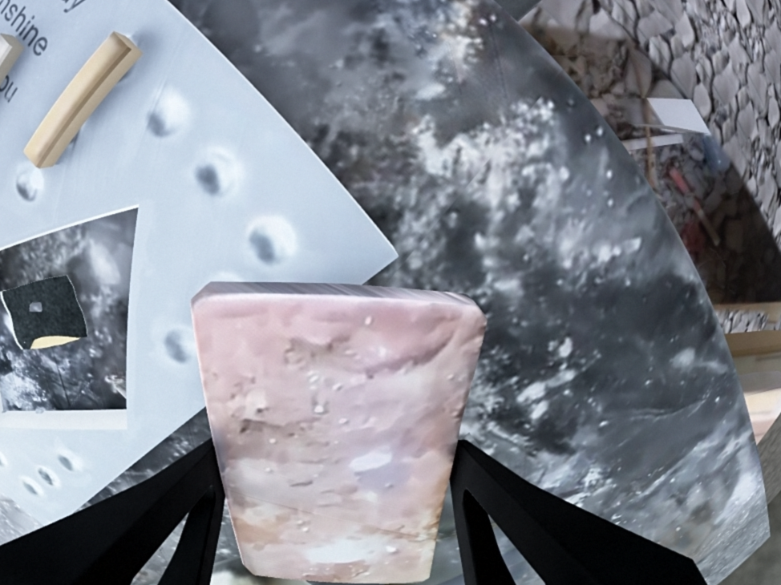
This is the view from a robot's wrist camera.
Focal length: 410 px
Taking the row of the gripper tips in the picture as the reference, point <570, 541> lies below it.
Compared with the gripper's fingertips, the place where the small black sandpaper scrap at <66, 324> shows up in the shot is higher.
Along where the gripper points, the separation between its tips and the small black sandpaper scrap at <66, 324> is 3.4cm.
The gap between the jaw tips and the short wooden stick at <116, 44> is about 13.1cm.
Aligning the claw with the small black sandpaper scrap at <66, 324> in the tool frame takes 10.5cm left and 2.6cm up.
